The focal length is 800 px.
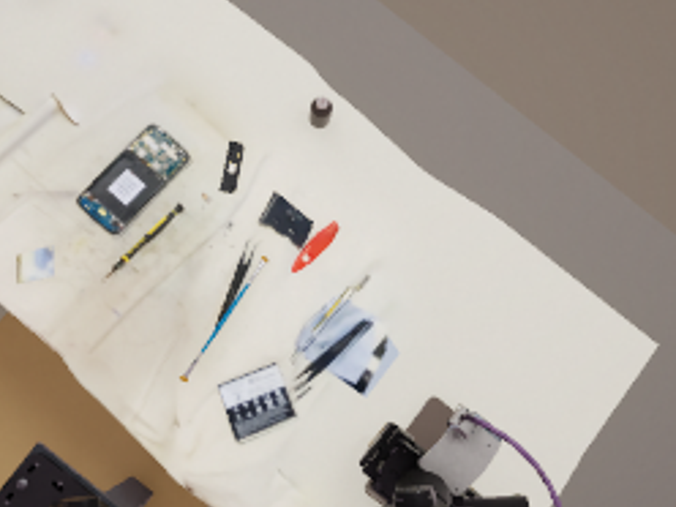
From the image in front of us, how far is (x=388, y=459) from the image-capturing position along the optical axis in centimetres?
83.8

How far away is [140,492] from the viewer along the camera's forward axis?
1.157 metres

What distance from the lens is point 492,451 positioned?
0.831 m

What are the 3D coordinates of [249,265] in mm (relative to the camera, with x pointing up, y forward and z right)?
(-13, 962, -107)

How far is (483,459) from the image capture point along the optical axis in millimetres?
828

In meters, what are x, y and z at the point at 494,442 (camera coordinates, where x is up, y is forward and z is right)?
(-0.190, 0.834, 0.159)

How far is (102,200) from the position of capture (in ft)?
3.146

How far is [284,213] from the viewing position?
0.977m

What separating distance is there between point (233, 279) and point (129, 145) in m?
0.210

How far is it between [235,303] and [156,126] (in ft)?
0.796

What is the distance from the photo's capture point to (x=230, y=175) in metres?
0.981

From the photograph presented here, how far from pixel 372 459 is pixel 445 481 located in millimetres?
82

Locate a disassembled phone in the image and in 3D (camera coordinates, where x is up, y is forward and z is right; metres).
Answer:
(104, 208), at (0.056, 0.955, -0.282)

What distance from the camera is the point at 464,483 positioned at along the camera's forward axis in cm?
82.7
